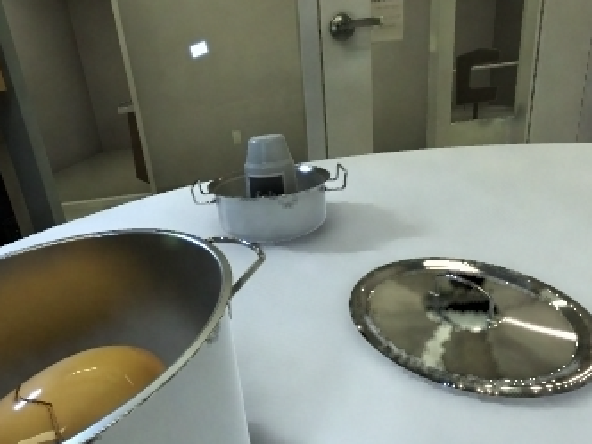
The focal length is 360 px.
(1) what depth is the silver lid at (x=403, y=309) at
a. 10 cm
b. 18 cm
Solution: b. 18 cm
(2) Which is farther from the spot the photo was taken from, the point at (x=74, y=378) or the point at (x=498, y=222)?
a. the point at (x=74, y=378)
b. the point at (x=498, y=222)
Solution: b. the point at (x=498, y=222)
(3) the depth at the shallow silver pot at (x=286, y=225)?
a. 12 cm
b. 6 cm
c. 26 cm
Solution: c. 26 cm
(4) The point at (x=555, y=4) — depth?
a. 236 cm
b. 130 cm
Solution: b. 130 cm
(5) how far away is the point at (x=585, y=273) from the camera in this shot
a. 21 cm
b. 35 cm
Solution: a. 21 cm
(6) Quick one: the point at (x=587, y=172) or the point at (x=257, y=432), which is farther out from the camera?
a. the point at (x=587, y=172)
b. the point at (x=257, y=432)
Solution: a. the point at (x=587, y=172)
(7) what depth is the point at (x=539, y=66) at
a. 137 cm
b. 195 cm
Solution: a. 137 cm
